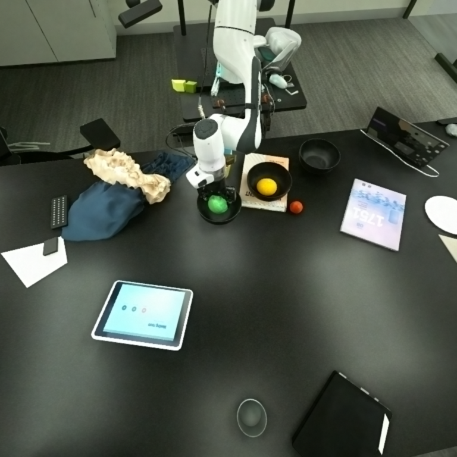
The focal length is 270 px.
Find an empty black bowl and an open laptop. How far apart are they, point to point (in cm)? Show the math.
Empty black bowl: at (313, 149), depth ≈ 121.1 cm
Open laptop: at (409, 149), depth ≈ 116.9 cm
Difference across the image ≈ 39.9 cm
Depth difference = 121.1 - 116.9 = 4.2 cm
Straight-line distance = √(difference across the image² + depth difference²) = √(39.9² + 4.2²) = 40.1 cm
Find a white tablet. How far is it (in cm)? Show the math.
Location: (125, 304)
Edge pixels: (102, 308), (187, 320)
Size in the image = √((187 - 102)² + (320 - 308)²) = 86 px
Physical size ≈ 26.5 cm
Distance = focal length · physical size / size in the image = 270 · 26.5 / 86 = 83.2 cm
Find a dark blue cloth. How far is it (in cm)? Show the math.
Location: (105, 199)
Edge pixels: (69, 240), (127, 187)
Size in the image = √((127 - 69)² + (240 - 187)²) = 79 px
Physical size ≈ 29.4 cm
Distance = focal length · physical size / size in the image = 270 · 29.4 / 79 = 100.5 cm
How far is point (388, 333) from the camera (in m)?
0.879
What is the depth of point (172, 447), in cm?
73.0
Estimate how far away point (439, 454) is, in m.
1.321
